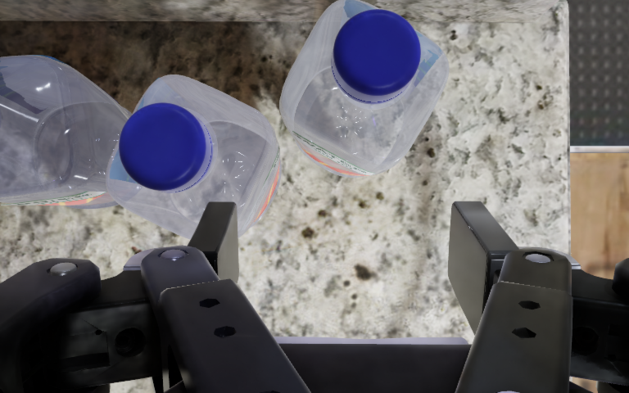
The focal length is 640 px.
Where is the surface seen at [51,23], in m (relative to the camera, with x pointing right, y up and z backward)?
(-0.164, 0.108, -0.399)

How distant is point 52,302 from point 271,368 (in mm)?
47

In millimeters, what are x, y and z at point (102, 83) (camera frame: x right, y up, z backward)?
(-132, 70, -398)

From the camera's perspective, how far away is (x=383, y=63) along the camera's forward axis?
0.22 m

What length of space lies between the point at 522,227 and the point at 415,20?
0.475ft

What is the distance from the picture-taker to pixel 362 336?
1.294ft

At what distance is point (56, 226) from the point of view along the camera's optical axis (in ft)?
1.30

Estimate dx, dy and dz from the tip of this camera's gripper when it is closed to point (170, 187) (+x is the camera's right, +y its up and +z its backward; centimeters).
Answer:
(-5.7, 1.3, -4.9)

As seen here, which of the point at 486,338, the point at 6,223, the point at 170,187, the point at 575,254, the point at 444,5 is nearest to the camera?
the point at 486,338

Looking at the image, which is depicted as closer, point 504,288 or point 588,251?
point 504,288

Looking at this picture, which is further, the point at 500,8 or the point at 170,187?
the point at 500,8

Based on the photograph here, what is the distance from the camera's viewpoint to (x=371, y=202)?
1.303 ft

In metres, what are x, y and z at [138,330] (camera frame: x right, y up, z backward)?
(-0.032, -0.025, -0.118)

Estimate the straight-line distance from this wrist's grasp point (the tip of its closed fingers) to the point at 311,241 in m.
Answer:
0.23

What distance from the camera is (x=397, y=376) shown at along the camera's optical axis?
8.4 cm

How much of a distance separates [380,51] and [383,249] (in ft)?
0.65

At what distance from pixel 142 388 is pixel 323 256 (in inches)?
5.43

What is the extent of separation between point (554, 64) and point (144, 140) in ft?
0.94

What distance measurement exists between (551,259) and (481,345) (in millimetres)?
46

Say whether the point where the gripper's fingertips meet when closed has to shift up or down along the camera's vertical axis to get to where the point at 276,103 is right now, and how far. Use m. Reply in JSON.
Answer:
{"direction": "up", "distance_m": 0.068}

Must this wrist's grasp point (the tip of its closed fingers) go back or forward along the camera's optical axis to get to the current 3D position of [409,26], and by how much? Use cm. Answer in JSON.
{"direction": "forward", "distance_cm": 5.0}

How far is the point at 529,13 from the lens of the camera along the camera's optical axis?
38.2 cm

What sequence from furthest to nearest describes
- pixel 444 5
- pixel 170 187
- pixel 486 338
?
1. pixel 444 5
2. pixel 170 187
3. pixel 486 338

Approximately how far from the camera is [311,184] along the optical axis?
397 millimetres

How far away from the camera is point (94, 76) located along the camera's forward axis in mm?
398

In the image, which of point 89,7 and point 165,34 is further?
point 165,34

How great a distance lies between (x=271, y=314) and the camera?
15.53 inches
